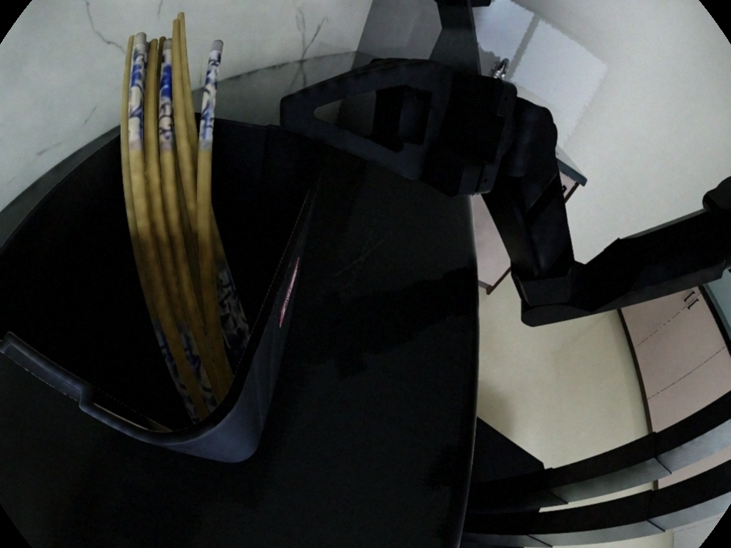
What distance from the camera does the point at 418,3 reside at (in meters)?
1.042

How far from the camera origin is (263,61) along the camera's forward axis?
0.617 m

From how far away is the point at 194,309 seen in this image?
0.413 ft

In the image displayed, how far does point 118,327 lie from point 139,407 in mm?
51

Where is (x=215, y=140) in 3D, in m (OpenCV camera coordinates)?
(-0.082, -0.073, 0.138)

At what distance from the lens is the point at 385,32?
1.196m

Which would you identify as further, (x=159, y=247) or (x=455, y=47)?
(x=455, y=47)

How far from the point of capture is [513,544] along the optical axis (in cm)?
36.1

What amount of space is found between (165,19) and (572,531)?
99.6cm

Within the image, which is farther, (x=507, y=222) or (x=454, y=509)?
(x=507, y=222)

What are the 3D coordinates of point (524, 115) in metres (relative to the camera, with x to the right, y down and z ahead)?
(0.105, -0.105, 0.158)

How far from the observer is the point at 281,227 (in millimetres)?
184

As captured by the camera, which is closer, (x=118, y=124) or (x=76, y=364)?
(x=76, y=364)

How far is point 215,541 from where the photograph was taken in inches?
3.89

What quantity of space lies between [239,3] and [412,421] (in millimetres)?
756

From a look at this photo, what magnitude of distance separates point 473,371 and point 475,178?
0.507 ft

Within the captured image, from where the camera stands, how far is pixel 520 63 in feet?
3.688
